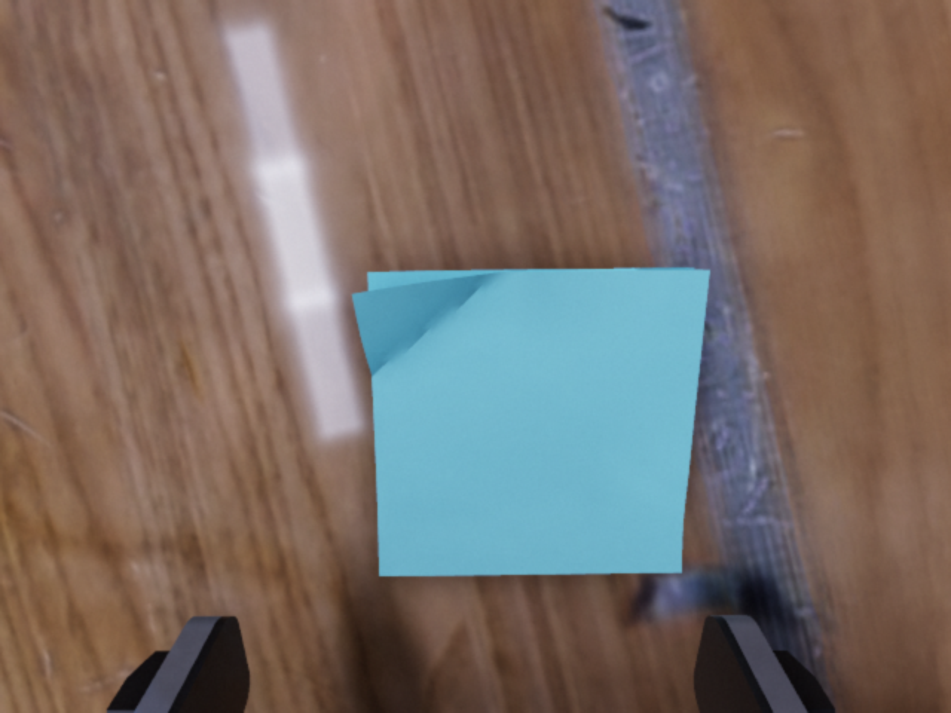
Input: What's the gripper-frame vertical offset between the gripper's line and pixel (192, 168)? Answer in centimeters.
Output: I'd say 8.1 centimeters up.
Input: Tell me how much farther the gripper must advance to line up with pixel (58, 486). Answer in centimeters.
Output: Approximately 4.2 centimeters.
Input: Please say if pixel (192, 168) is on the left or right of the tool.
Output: Should be left.
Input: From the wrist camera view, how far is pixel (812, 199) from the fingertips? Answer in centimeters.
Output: approx 13.1 centimeters
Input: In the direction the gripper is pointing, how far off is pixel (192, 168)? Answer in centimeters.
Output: Around 7.1 centimeters to go.
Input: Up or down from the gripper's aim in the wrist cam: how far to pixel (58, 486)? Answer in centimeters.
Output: Jog 0.2 centimeters up.
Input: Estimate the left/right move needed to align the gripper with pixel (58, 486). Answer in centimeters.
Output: Close to 11.0 centimeters to the left.
